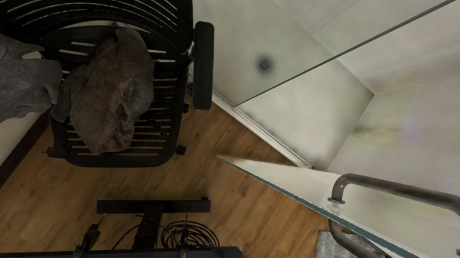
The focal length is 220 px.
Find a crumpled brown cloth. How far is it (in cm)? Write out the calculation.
Location: (93, 122)
Edges: (98, 57), (105, 152)
Apparent size = √((105 - 98)² + (152 - 57)²) = 95 px
Actual size ≈ 30.2 cm
Distance = focal length · actual size / apparent size = 220 · 30.2 / 95 = 69.9 cm
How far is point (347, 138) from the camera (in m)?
1.502
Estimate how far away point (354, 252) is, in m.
0.357
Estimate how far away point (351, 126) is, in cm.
150.6
